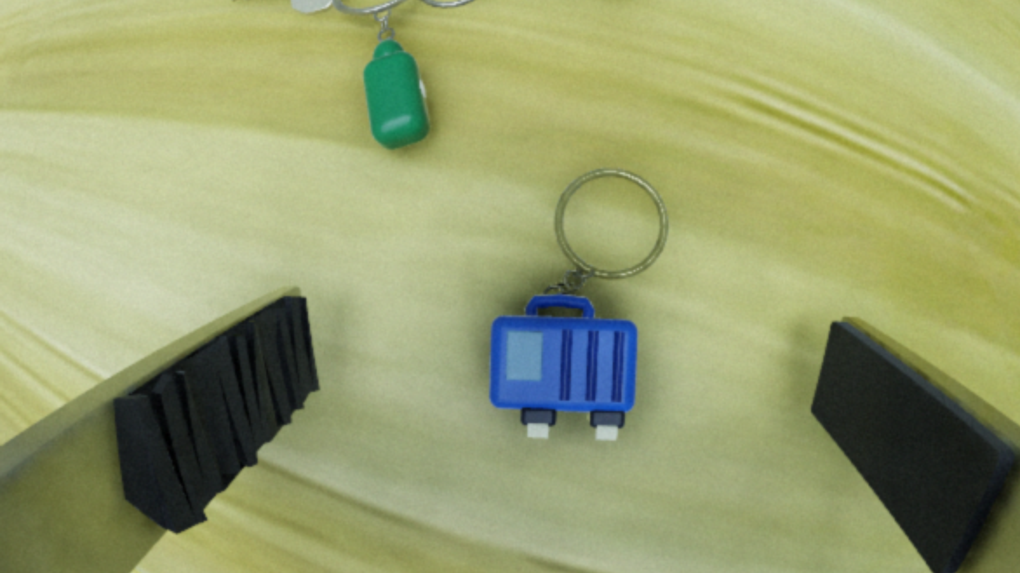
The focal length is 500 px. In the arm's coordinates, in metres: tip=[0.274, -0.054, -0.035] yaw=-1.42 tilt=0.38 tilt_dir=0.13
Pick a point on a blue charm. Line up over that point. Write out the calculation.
Blue charm: pixel (519, 364)
Where the gripper would land: (568, 354)
Offset right in the picture ≈ -0.009 m
Offset up in the picture ≈ -0.003 m
Picture right, in the arm's axes = (cos(yaw), sin(yaw)) = (cos(-1.42), sin(-1.42)) = (0.150, -0.989)
Picture up, in the arm's axes = (-sin(yaw), cos(yaw)) = (0.989, 0.150)
Move = offset right × picture right + offset up × picture up = -0.009 × (0.150, -0.989) + (-0.003) × (0.989, 0.150) = (-0.004, 0.008) m
New position = tip + move = (0.274, -0.054) + (-0.004, 0.008) = (0.270, -0.046) m
Distance to move = √((-0.004)² + 0.008²) = 0.009 m
Already lined up (within 0.02 m)? 0.009 < 0.02, so yes
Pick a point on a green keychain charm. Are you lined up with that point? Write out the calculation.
Green keychain charm: pixel (404, 119)
Where the gripper would land: (568, 354)
Offset right in the picture ≈ -0.036 m
Offset up in the picture ≈ 0.047 m
Picture right, in the arm's axes = (cos(yaw), sin(yaw)) = (cos(-1.42), sin(-1.42)) = (0.150, -0.989)
Picture up, in the arm's axes = (-sin(yaw), cos(yaw)) = (0.989, 0.150)
Move = offset right × picture right + offset up × picture up = -0.036 × (0.150, -0.989) + 0.047 × (0.989, 0.150) = (0.041, 0.043) m
New position = tip + move = (0.274, -0.054) + (0.041, 0.043) = (0.315, -0.011) m
Distance to move = √(0.041² + 0.043²) = 0.059 m
Lined up (within 0.02 m)? 0.059 ≥ 0.02, so no
